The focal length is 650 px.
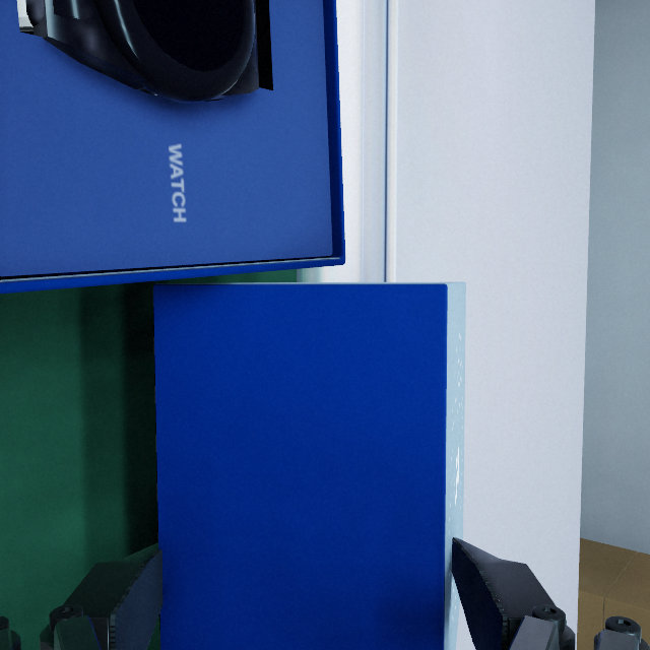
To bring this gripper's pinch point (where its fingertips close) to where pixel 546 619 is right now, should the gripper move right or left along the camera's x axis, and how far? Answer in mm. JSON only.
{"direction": "right", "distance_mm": 46}

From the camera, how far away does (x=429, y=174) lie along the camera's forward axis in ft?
1.25

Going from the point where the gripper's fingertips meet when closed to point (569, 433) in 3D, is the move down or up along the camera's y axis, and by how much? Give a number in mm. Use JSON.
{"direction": "down", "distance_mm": 34}

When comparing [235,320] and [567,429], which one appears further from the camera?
[567,429]

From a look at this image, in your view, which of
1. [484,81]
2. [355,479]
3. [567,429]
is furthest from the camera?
[567,429]

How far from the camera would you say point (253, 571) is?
0.17 metres

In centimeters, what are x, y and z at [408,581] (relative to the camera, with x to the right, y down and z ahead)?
(2.0, 6.2, 15.9)

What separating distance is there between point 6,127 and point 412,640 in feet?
0.47

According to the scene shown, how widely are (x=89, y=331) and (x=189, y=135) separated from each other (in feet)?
0.29

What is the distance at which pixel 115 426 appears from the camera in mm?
223

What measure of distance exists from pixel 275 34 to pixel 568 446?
0.53m

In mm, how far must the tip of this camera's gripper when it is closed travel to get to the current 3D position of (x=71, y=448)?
83

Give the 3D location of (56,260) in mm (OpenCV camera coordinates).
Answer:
(-53, -13, 128)

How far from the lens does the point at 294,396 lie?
0.16 m

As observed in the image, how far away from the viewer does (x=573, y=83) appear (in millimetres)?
571

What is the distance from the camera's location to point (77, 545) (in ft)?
0.70

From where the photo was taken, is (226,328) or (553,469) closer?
(226,328)

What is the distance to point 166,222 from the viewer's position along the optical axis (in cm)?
14.8

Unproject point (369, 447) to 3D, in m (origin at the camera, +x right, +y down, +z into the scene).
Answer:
(0.011, 0.030, 0.159)

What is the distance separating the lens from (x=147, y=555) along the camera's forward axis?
0.558 ft

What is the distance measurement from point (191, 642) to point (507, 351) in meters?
0.36

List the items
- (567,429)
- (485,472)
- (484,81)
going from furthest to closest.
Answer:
(567,429) → (485,472) → (484,81)

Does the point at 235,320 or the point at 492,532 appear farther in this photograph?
the point at 492,532

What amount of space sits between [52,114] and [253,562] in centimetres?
11.6

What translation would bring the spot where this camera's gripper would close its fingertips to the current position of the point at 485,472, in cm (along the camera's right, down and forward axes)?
(11.7, 3.8, 26.1)

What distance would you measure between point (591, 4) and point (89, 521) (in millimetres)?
617

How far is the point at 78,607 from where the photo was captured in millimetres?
129
